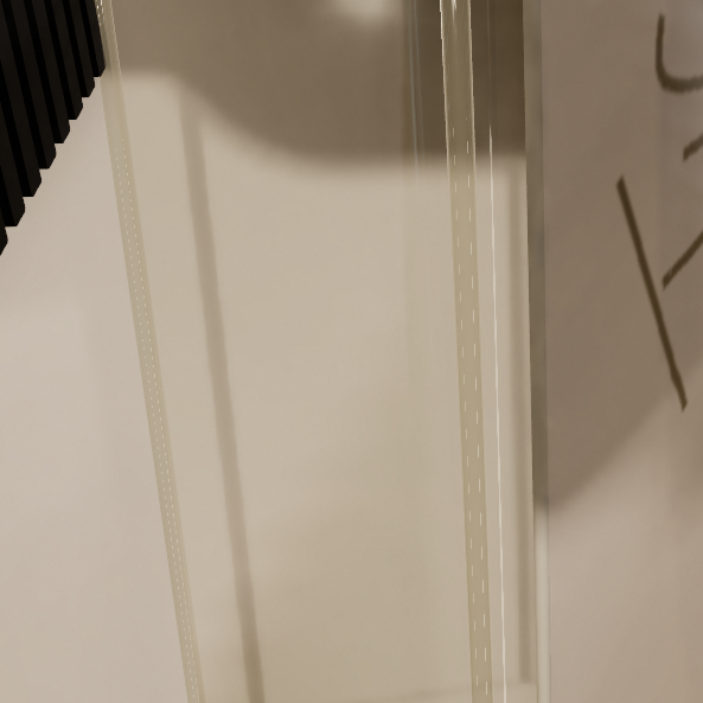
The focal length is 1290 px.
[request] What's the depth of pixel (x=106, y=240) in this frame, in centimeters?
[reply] 14.2 centimeters or so.
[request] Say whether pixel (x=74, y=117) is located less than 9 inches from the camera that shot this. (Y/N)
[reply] Y
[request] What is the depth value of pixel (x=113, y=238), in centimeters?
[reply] Roughly 14.1 centimeters from the viewpoint.
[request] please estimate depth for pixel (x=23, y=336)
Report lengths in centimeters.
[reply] Estimated at 14.7 centimeters.
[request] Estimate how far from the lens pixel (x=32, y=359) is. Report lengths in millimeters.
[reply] The camera is 148 millimeters from pixel (x=32, y=359).
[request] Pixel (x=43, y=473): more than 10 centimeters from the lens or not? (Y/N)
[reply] Y
